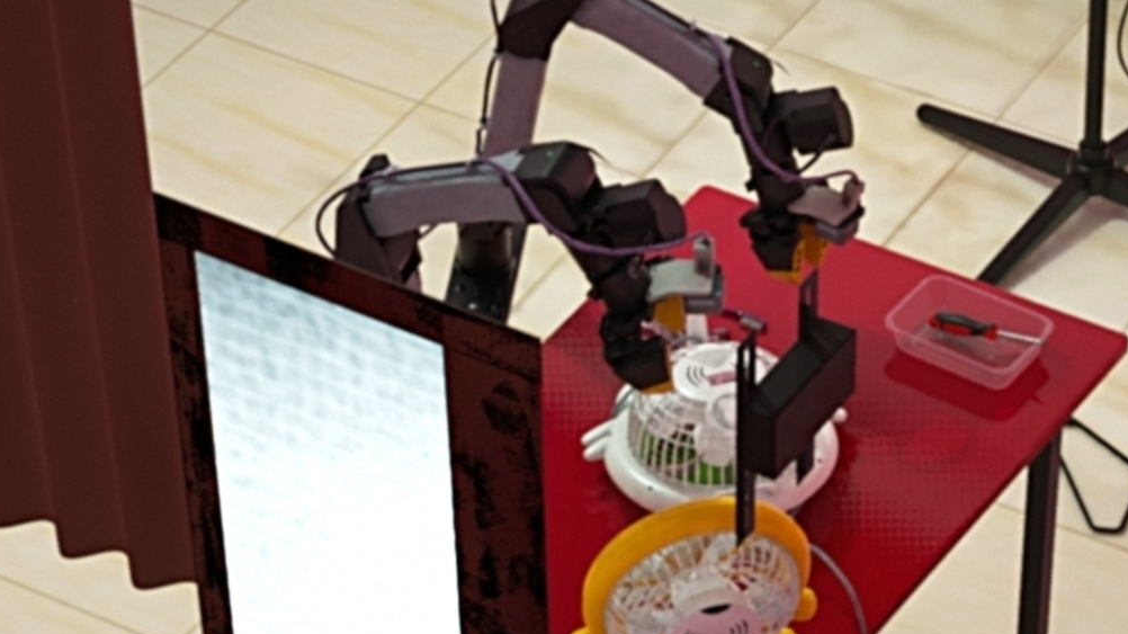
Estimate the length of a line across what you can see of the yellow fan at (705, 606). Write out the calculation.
Real size ~ 21.7 cm
Opposite edges: (584, 584), (788, 621)
Size in the image = sqrt((788 - 584)**2 + (621 - 584)**2) = 207 px
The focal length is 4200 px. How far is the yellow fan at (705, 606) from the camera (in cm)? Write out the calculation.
Depth = focal length * real size / size in the image = 4200 * 21.7 / 207 = 440.3 cm
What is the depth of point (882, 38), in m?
6.61
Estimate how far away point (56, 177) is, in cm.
387.6
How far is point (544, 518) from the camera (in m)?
3.72
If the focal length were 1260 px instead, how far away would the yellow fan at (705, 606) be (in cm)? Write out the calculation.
Depth = focal length * real size / size in the image = 1260 * 21.7 / 207 = 132.1 cm
